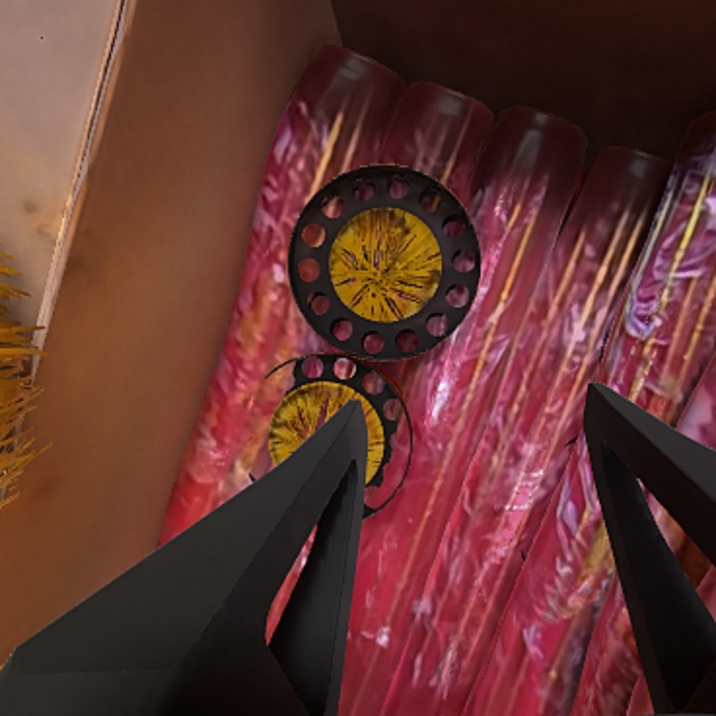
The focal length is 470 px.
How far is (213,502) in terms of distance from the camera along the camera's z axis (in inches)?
18.23

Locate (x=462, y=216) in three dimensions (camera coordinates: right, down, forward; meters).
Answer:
(0.096, -0.120, 0.381)

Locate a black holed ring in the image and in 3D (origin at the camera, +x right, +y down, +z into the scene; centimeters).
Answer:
(322, 251), at (-2.1, -9.3, 41.8)

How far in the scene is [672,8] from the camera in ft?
0.87

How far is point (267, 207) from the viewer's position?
0.43m

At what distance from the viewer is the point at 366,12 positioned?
430mm

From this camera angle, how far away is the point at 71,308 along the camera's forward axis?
0.819 ft

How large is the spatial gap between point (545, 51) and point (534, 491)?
15.09 inches

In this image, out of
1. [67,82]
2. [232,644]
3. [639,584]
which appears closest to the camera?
[232,644]

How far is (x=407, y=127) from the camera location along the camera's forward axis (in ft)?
1.32

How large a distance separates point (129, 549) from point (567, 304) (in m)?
0.41

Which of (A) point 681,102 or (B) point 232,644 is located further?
(A) point 681,102

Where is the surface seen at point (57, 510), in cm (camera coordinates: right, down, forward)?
(-15.4, 8.3, 30.0)

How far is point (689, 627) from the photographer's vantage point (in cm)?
7.6

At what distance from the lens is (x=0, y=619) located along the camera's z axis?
0.28 m

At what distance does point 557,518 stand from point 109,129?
14.67 inches

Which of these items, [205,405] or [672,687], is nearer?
[672,687]

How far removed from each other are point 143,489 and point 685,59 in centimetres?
53.1
